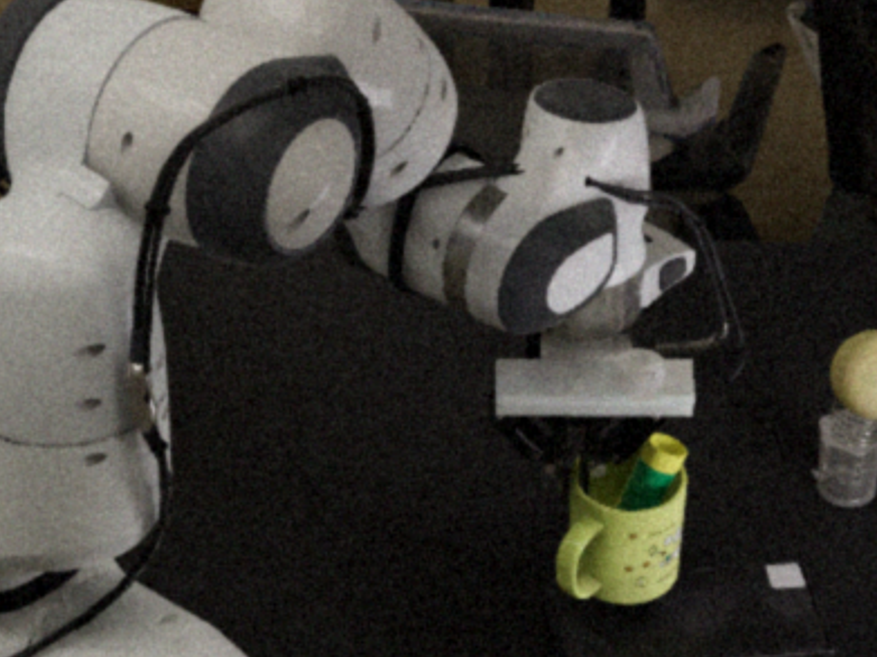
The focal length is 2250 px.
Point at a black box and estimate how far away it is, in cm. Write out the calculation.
Position in the image: (709, 611)
Edge pixels: (563, 629), (814, 609)
Size in the image = √((814 - 563)² + (629 - 609)²) = 252 px
Physical size ≈ 19.4 cm
Depth = focal length · physical size / size in the image = 2250 · 19.4 / 252 = 173.2 cm
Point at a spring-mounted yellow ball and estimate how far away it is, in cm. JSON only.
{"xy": [866, 386], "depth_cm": 180.4}
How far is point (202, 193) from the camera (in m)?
1.08
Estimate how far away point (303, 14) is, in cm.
116.9
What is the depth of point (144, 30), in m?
1.12
